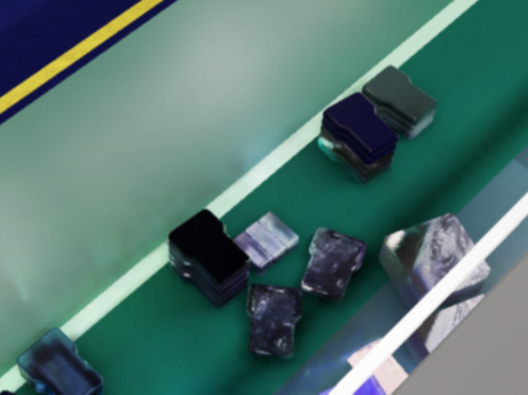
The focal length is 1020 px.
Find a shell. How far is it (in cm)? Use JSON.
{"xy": [386, 84], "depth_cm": 221.6}
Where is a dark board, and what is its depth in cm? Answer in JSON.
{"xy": [333, 245], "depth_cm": 203.9}
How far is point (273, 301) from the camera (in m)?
1.965
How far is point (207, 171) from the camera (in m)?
2.167
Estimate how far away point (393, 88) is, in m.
2.209
